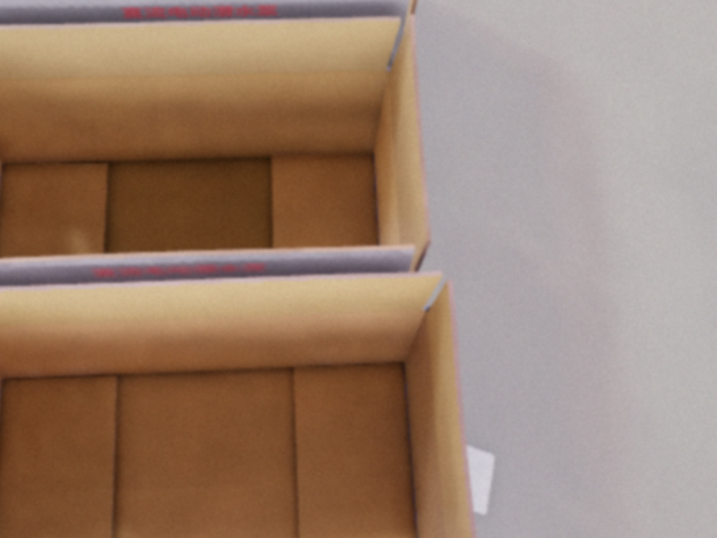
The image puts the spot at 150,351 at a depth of 35.5 inches.
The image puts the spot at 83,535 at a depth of 35.9 inches.
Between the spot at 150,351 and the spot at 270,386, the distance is 5.2 inches.
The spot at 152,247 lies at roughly 40.2 inches from the camera.
